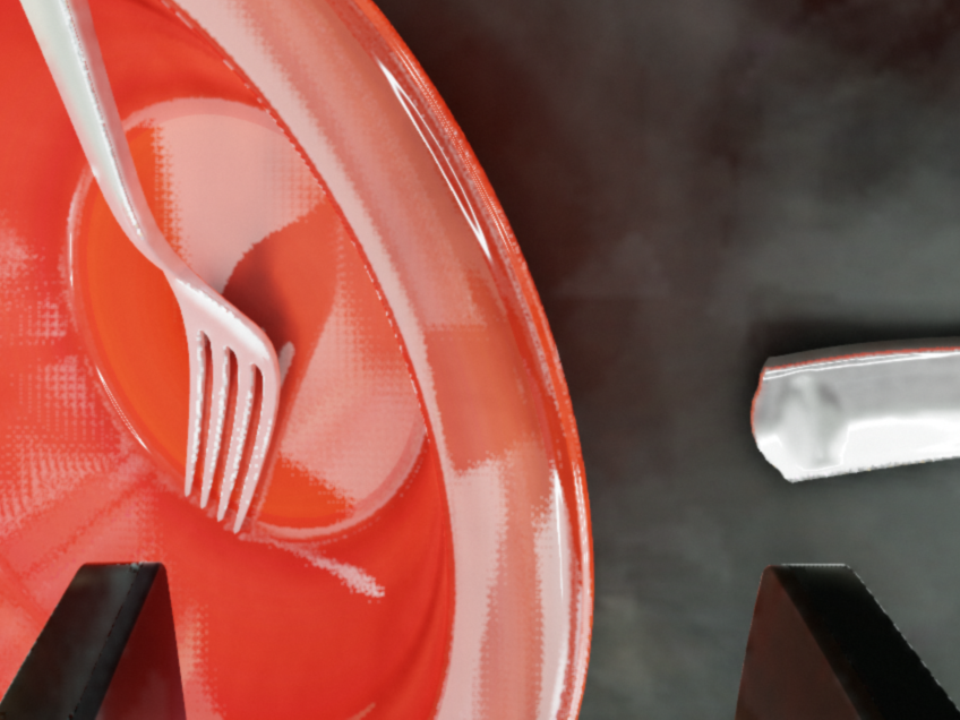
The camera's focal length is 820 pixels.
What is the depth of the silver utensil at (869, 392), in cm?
11.1
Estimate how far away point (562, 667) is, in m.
0.086
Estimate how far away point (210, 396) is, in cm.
17.5
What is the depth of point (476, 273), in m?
0.077
